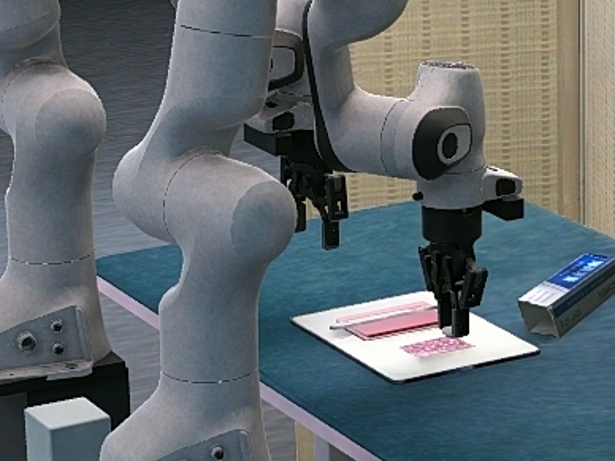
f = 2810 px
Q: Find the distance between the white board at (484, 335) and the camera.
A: 3.68 m
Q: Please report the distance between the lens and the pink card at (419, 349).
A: 3.63 m
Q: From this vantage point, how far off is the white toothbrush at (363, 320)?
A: 3.71 m
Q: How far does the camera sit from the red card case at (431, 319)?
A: 3.72 m
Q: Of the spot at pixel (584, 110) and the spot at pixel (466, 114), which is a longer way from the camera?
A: The spot at pixel (584, 110)
